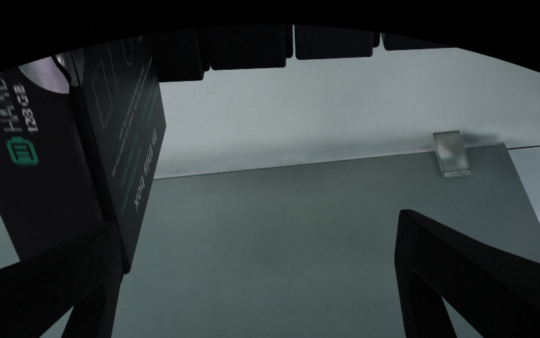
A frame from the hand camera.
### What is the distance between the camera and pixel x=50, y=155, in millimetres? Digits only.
205

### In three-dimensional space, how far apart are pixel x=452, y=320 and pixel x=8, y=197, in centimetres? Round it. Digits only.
43

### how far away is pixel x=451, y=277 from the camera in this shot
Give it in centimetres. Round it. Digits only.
10

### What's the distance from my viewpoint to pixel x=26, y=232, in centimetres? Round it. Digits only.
23

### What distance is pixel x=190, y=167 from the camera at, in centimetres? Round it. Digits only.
77

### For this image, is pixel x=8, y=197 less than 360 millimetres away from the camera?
yes

